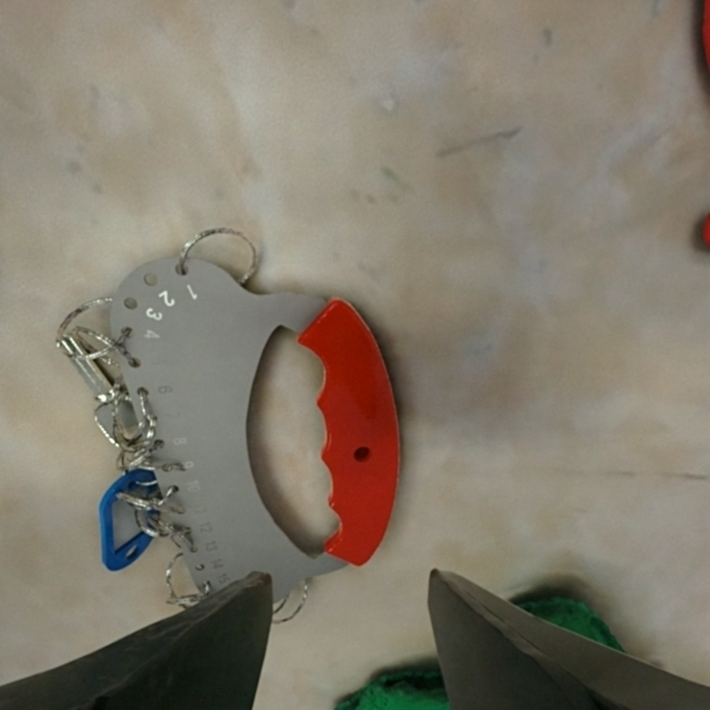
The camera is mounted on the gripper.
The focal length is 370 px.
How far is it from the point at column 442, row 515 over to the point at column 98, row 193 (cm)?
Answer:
17.7 centimeters
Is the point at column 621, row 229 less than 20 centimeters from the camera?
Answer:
yes
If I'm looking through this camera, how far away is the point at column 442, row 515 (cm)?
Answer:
16.4 centimeters
